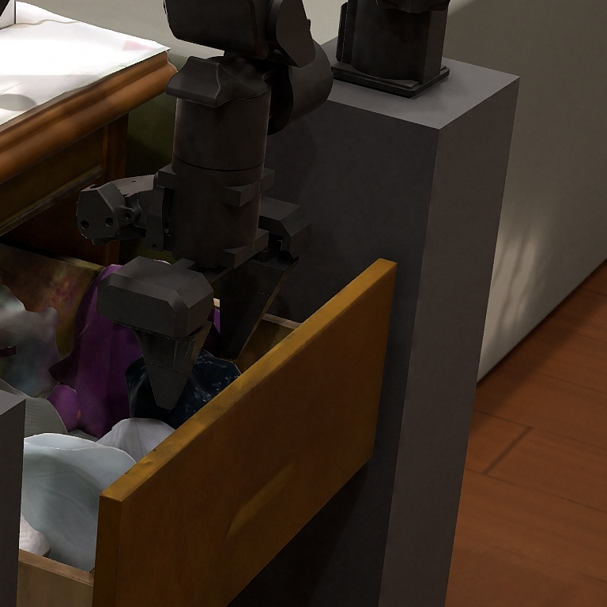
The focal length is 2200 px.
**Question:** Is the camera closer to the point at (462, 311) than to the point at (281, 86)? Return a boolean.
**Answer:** false

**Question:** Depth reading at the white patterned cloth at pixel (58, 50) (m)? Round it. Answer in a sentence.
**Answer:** From the lens, the white patterned cloth at pixel (58, 50) is about 1.5 m away.

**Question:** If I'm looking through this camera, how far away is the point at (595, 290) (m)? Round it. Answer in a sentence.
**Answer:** The distance between the lens and the point at (595, 290) is 2.4 m.

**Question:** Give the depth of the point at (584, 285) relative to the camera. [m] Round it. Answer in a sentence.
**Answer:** The point at (584, 285) sits 2.5 m from the camera.

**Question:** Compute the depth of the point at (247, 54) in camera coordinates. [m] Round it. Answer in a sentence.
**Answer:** The depth of the point at (247, 54) is 1.3 m.

